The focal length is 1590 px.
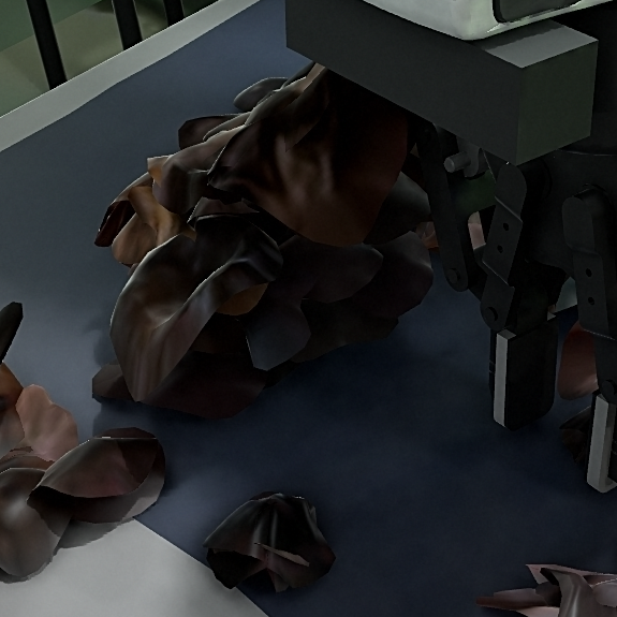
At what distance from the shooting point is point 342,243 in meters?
0.50

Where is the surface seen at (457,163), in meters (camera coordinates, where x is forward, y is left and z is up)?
(0.502, -0.047, 0.046)

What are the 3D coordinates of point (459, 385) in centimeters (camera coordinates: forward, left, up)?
(56.0, -5.3, -2.7)

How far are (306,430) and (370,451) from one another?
2.6cm

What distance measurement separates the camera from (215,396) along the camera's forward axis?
1.828 ft

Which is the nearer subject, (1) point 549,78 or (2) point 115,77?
(1) point 549,78

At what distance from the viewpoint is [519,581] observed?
48.5 cm

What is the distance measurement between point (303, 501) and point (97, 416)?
9.9 cm

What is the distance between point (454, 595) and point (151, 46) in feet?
1.29

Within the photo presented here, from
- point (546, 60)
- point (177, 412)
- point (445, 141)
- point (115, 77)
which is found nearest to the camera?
point (546, 60)

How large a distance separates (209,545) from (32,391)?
108mm

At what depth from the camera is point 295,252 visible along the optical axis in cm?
54.0

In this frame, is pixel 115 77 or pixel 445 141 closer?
pixel 445 141

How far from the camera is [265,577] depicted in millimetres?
500

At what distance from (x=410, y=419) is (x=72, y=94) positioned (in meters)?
0.29

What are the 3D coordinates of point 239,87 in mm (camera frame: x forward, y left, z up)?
(746, 32, 103)

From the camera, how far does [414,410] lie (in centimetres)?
55.3

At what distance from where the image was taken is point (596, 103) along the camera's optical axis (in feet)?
1.36

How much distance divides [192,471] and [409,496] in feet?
0.25

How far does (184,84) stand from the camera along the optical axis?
75.5 centimetres

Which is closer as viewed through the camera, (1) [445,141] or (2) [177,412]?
(1) [445,141]

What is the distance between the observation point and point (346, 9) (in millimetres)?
407

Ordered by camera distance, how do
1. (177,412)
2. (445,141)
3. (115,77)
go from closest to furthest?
(445,141)
(177,412)
(115,77)
